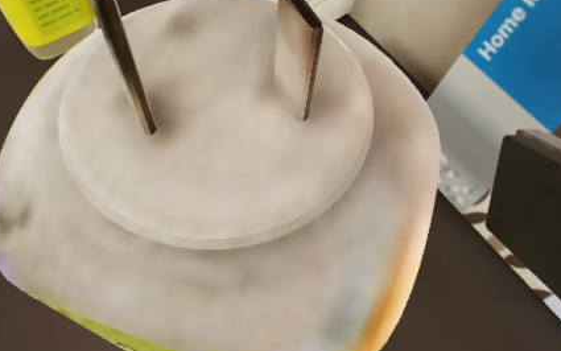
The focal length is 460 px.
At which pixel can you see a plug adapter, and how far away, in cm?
(229, 132), 5.0 cm

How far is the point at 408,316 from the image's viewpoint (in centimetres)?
24.8

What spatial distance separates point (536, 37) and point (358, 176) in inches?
8.48

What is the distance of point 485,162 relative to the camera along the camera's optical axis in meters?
0.26

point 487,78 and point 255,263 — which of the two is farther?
point 487,78

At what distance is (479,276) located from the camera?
10.30 inches

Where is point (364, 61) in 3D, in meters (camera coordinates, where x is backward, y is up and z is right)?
(-0.061, 0.015, 0.011)

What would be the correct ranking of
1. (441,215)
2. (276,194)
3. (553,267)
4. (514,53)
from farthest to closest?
(441,215) → (514,53) → (553,267) → (276,194)

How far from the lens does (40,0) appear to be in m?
0.28

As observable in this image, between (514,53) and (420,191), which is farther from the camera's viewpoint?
(514,53)

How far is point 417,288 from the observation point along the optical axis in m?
0.26

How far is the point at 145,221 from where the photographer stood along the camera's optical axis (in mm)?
44

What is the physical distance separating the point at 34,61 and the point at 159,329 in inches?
13.15

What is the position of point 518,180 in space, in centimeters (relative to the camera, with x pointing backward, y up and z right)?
(-8.1, -0.1, 4.1)

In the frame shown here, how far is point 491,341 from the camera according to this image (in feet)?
0.80

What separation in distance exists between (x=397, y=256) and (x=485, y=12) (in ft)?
0.82

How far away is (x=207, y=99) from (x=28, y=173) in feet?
0.07

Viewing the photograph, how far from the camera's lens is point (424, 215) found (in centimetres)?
5.6
